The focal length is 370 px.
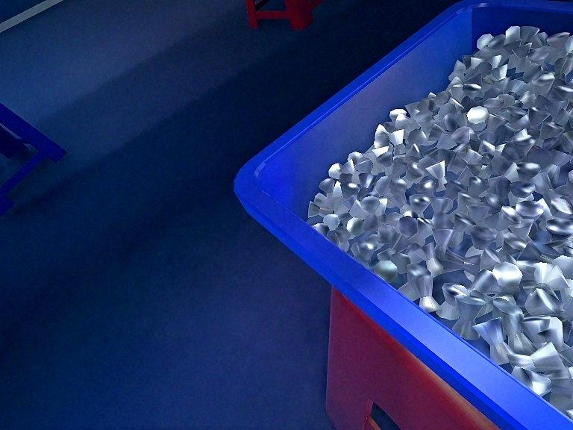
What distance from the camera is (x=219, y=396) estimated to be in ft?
2.367

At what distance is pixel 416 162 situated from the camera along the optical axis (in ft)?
0.877

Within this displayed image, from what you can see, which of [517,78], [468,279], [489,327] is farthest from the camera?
[517,78]

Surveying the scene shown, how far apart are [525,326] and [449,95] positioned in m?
0.194

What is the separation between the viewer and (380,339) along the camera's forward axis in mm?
244

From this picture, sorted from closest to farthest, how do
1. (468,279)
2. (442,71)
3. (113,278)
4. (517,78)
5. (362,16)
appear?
(468,279) < (517,78) < (442,71) < (113,278) < (362,16)

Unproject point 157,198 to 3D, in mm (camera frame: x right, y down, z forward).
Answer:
(-426, -53, 1206)

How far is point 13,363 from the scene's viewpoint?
0.936 metres

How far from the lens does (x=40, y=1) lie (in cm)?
39.7

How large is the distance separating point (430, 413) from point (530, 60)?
25.8cm

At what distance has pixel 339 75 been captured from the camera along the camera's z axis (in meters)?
1.365

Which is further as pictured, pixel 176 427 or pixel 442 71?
pixel 176 427

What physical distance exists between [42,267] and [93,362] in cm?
46.6

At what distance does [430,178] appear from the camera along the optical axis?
9.83 inches

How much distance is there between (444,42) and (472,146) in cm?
11.9

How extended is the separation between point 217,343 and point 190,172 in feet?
2.115

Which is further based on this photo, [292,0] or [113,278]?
[292,0]

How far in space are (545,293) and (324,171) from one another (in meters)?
0.169

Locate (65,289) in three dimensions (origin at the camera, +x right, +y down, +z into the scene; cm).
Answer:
(-63.8, 21.4, 105.6)

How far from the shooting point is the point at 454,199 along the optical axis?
247mm

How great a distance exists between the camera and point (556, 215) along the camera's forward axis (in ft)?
0.669

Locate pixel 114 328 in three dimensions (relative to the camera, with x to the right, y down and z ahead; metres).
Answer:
(-0.427, 0.282, 0.909)

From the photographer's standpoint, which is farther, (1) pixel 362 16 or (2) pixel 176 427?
(1) pixel 362 16
